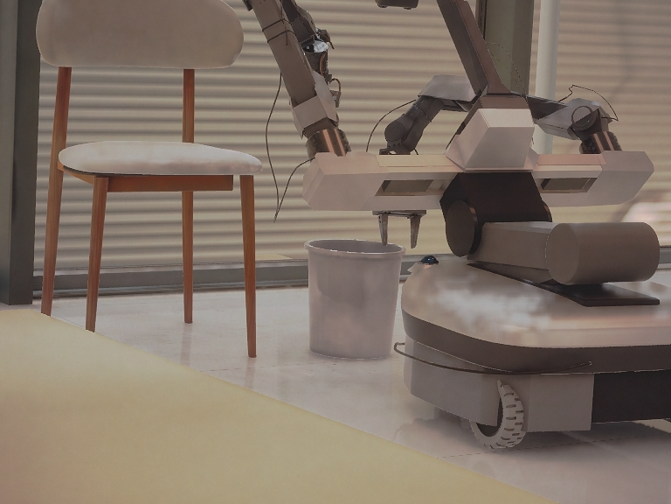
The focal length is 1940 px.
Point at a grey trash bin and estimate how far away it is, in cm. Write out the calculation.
Pixel: (360, 268)
Edges: (308, 299), (397, 299)
Size in the image = 397 - 308 = 89 px
True size: about 19.7 cm
Distance from the camera = focal length * true size / size in the image = 1940 * 19.7 / 89 = 429.4 cm
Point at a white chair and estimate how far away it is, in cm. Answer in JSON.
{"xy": [127, 169], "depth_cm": 405.7}
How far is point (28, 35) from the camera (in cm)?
467.4
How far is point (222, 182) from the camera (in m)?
4.19
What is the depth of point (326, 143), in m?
3.82
